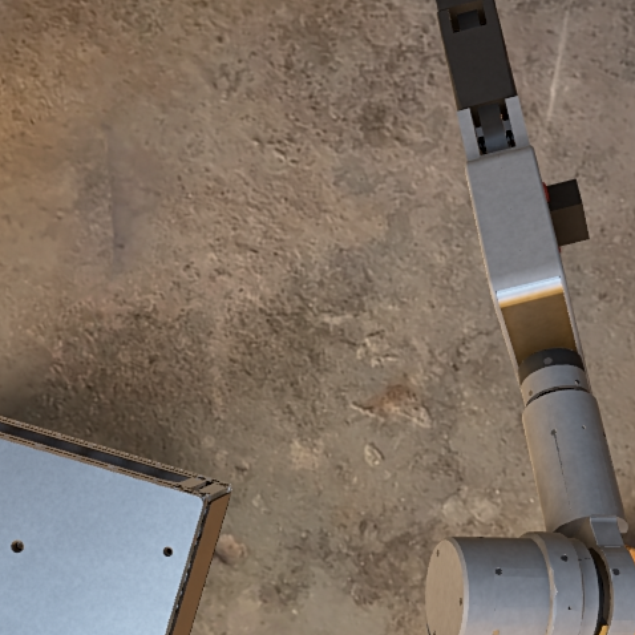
From where the picture was taken, the spot at <197, 595> is about 1.5 m away.
The depth of the spot at <594, 55> is 1.8 m.
Measured in 3D, the distance from the spot at <617, 331> to the spot at <594, 55> is 0.4 m.
The camera sees the spot at <294, 468> at a depth of 1.8 m.
